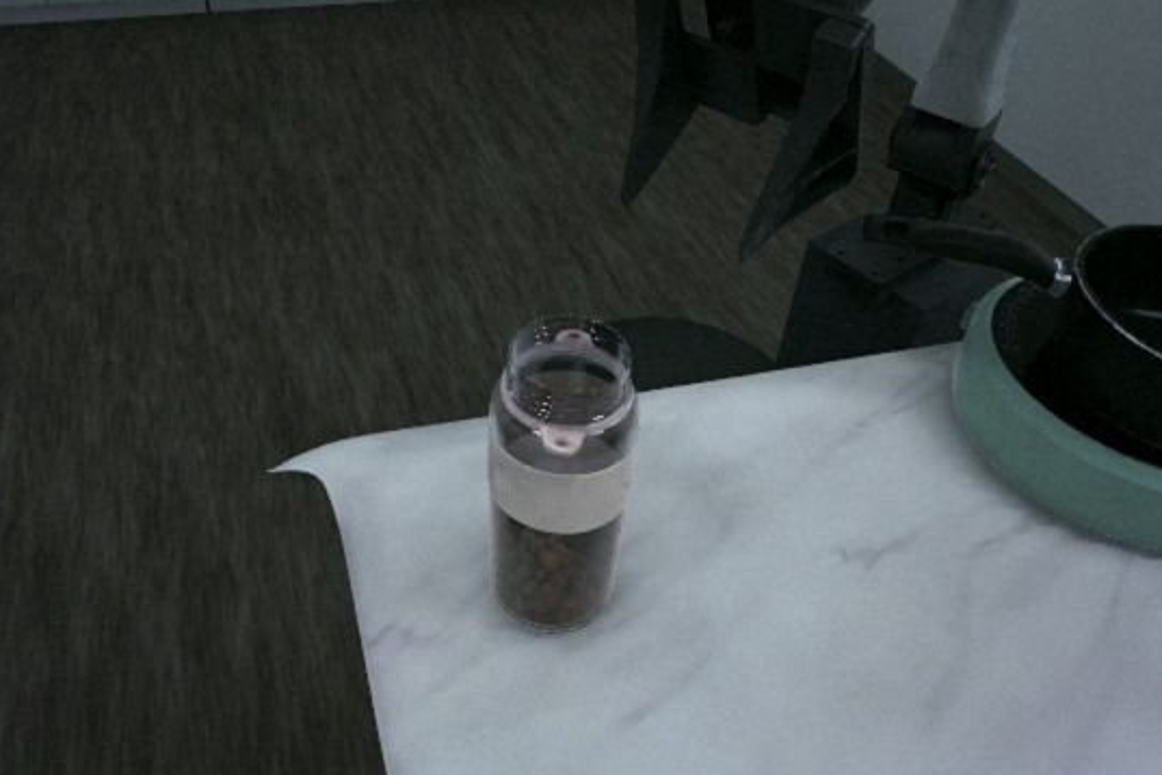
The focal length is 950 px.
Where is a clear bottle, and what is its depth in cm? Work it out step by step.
Pixel: (587, 447)
Opposite edges: (487, 469), (631, 476)
Apparent span = √((631 - 487)² + (476 - 469)²) = 144 px
Physical span ≈ 7.9 cm
Depth = focal length × physical span / apparent span = 950 × 7.9 / 144 = 52.1 cm
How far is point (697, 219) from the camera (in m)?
2.332
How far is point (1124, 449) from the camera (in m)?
0.652
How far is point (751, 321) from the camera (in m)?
2.043
